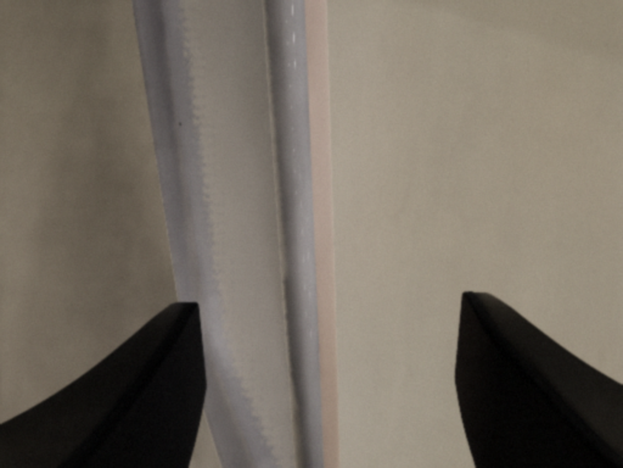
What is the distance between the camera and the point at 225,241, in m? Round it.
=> 0.20 m
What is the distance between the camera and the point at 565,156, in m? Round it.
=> 0.39 m
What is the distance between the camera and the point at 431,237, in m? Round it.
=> 0.36 m
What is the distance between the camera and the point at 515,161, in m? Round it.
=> 0.38 m
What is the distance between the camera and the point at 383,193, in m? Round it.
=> 0.36 m
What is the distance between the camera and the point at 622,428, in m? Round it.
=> 0.07 m
